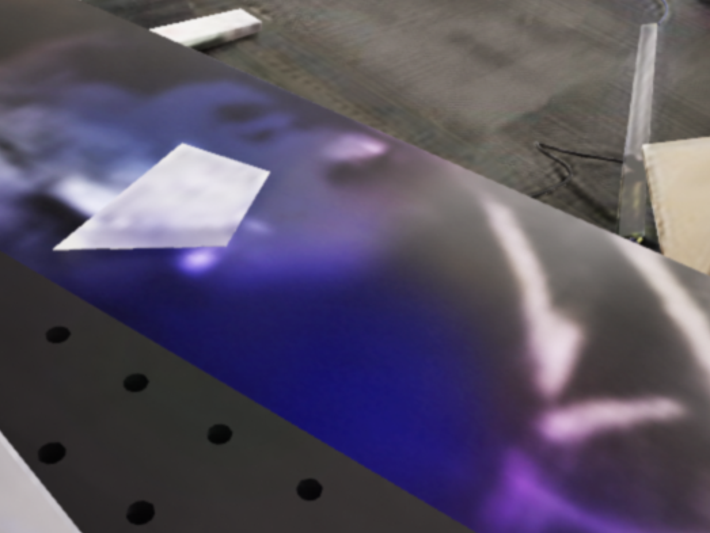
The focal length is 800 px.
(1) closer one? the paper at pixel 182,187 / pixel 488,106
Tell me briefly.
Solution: The paper at pixel 182,187.
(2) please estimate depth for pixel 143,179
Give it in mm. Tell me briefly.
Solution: About 274 millimetres from the camera.
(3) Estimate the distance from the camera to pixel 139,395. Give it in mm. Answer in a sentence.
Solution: Pixel 139,395 sits about 193 millimetres away.
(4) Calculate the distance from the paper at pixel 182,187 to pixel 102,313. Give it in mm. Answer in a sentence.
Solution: It's about 73 millimetres.
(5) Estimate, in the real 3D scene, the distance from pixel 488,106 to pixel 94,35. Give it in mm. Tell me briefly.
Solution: Looks like 1597 millimetres.
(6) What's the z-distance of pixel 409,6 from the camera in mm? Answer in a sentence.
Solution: Its depth is about 2208 millimetres.
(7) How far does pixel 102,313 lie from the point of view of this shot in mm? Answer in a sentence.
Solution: The camera is 212 millimetres from pixel 102,313.
